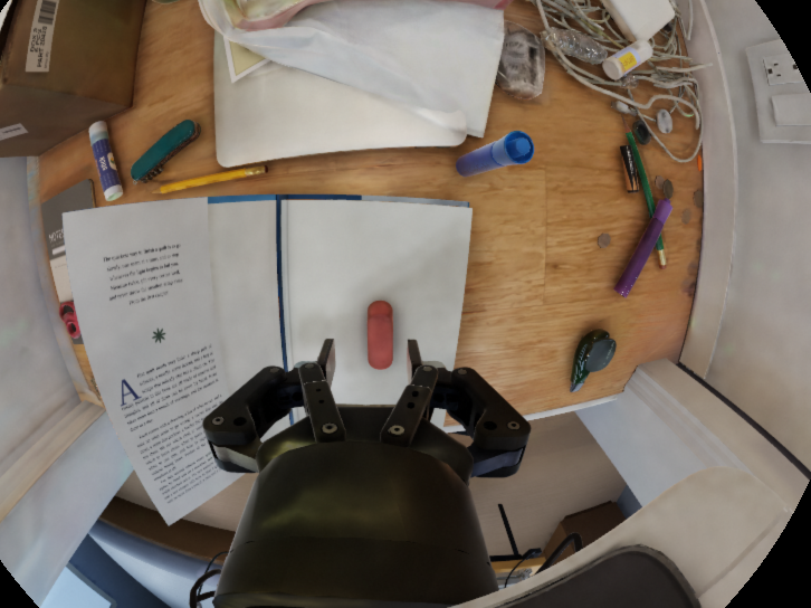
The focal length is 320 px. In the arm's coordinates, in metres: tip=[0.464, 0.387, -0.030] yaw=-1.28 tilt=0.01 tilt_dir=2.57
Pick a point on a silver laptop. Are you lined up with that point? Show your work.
Silver laptop: pixel (324, 113)
Spot straight below the gripper: (373, 324)
Offset right in the image ≈ -0.039 m
Offset up in the image ≈ 0.170 m
Image right, in the arm's axes = (cos(yaw), sin(yaw)) = (cos(-1.28), sin(-1.28)) = (0.287, -0.958)
Image up, in the arm's axes = (-sin(yaw), cos(yaw)) = (0.958, 0.287)
Move = offset right × image right + offset up × image up = -0.039 × (0.287, -0.958) + 0.170 × (0.958, 0.287) = (0.152, 0.086) m
New position = tip + move = (0.464, 0.387) + (0.152, 0.086) = (0.616, 0.473) m
Distance to move = √(0.152² + 0.086²) = 0.175 m
Lined up (within 0.02 m)? 0.175 ≥ 0.02, so no
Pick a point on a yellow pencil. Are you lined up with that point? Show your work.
Yellow pencil: pixel (258, 170)
Spot straight below the gripper: (373, 324)
Offset right in the image ≈ -0.100 m
Offset up in the image ≈ 0.127 m
Image right, in the arm's axes = (cos(yaw), sin(yaw)) = (cos(-1.28), sin(-1.28)) = (0.287, -0.958)
Image up, in the arm's axes = (-sin(yaw), cos(yaw)) = (0.958, 0.287)
Move = offset right × image right + offset up × image up = -0.100 × (0.287, -0.958) + 0.127 × (0.958, 0.287) = (0.093, 0.132) m
New position = tip + move = (0.464, 0.387) + (0.093, 0.132) = (0.557, 0.519) m
Distance to move = √(0.093² + 0.132²) = 0.161 m
Lined up (within 0.02 m)? 0.161 ≥ 0.02, so no
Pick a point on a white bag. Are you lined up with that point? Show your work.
White bag: pixel (378, 38)
Spot straight below the gripper: (373, 324)
Offset right in the image ≈ 0.005 m
Offset up in the image ≈ 0.229 m
Image right, in the arm's axes = (cos(yaw), sin(yaw)) = (cos(-1.28), sin(-1.28)) = (0.287, -0.958)
Image up, in the arm's axes = (-sin(yaw), cos(yaw)) = (0.958, 0.287)
Move = offset right × image right + offset up × image up = 0.005 × (0.287, -0.958) + 0.229 × (0.958, 0.287) = (0.221, 0.061) m
New position = tip + move = (0.464, 0.387) + (0.221, 0.061) = (0.685, 0.448) m
Distance to move = √(0.221² + 0.061²) = 0.229 m
Lined up (within 0.02 m)? 0.229 ≥ 0.02, so no
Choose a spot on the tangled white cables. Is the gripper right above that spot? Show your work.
Tangled white cables: pixel (581, 15)
Spot straight below the gripper: (373, 324)
Offset right in the image ≈ 0.198 m
Offset up in the image ≈ 0.296 m
Image right, in the arm's axes = (cos(yaw), sin(yaw)) = (cos(-1.28), sin(-1.28)) = (0.287, -0.958)
Image up, in the arm's axes = (-sin(yaw), cos(yaw)) = (0.958, 0.287)
Move = offset right × image right + offset up × image up = 0.198 × (0.287, -0.958) + 0.296 × (0.958, 0.287) = (0.340, -0.105) m
New position = tip + move = (0.464, 0.387) + (0.340, -0.105) = (0.804, 0.282) m
Distance to move = √(0.340² + (-0.105)²) = 0.356 m
Lined up (within 0.02 m)? 0.356 ≥ 0.02, so no
